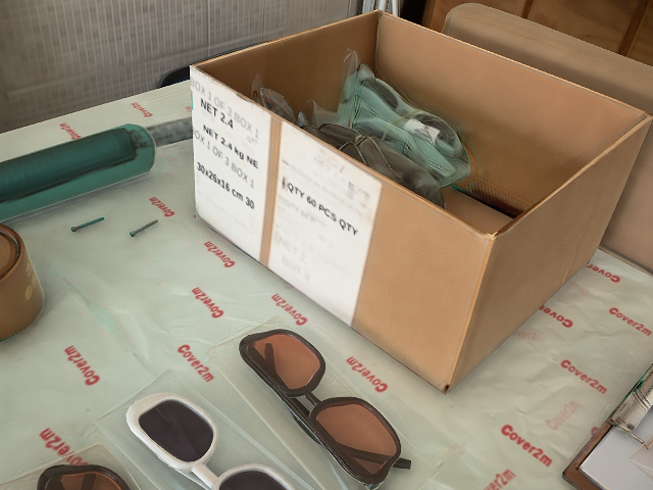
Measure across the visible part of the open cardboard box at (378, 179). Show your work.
Actual size ~ 37.5 cm
Opposite edges: (190, 97), (581, 268)
Apparent size = sqrt((581 - 190)**2 + (268 - 97)**2) = 427 px
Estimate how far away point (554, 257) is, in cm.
53.4
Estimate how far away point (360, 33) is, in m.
0.696
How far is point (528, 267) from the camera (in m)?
0.490
